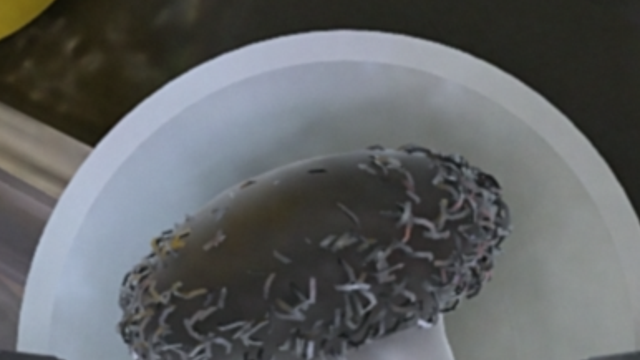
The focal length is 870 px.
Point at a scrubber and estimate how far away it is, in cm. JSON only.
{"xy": [368, 229], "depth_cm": 11.0}
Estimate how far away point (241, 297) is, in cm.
10.8
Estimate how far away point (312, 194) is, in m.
0.11
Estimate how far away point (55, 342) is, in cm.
12.5
